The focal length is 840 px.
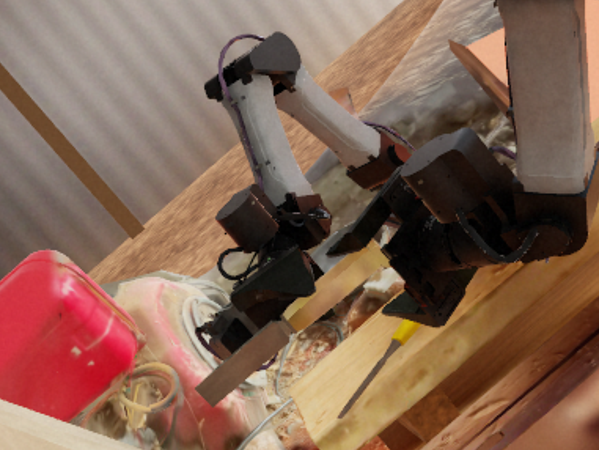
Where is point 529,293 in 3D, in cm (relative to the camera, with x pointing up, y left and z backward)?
(-8.9, -29.8, -110.5)

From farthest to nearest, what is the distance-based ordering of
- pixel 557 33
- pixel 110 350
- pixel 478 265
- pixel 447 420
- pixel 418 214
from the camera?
pixel 110 350 → pixel 447 420 → pixel 418 214 → pixel 478 265 → pixel 557 33

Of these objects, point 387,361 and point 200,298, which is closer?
point 387,361

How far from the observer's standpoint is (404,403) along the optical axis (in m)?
1.100

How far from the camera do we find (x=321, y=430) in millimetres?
1084

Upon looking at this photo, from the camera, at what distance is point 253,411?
158.5 cm

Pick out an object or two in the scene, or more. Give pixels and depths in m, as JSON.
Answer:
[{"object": "coiled cord", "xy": [139, 370], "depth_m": 1.432}, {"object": "wide wooden handled chisel", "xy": [258, 343], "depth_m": 0.906}, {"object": "yellow handled chisel", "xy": [401, 334], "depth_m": 1.115}]

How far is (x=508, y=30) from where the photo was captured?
623 millimetres

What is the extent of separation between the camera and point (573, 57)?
61.9 cm

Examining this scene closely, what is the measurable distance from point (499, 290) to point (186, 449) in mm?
730

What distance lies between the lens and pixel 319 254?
203.0 centimetres

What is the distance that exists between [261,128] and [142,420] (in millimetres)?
681

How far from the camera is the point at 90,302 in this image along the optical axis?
1374 millimetres

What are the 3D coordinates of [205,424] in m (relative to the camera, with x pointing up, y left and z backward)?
(-0.348, 0.165, -1.470)

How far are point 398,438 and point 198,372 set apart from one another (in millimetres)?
397

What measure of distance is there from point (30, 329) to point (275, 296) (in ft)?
1.841

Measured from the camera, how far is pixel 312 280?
2.976 ft
